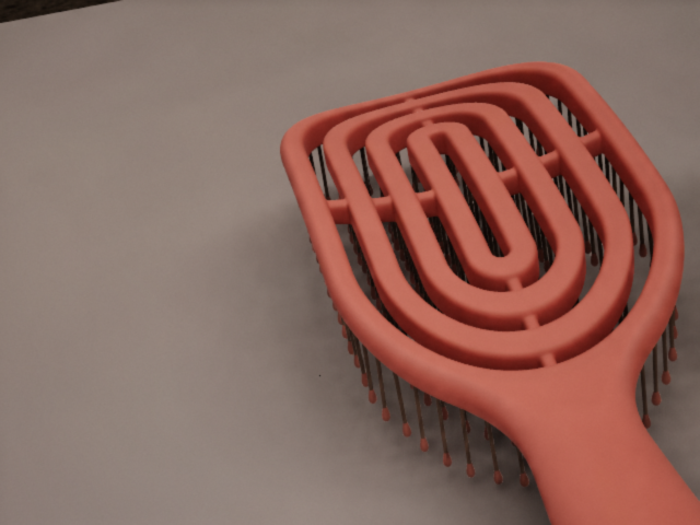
In this image, the depth of the pink hairbrush near (576, 447) is roughly 25 cm.
The vector from pixel (256, 231) to the pink hairbrush near (576, 447) has a length of 14 cm.
When pixel (256, 231) and pixel (247, 46) are compared by distance to the camera, the closer is pixel (256, 231).
The depth of pixel (586, 296) is 28 cm.
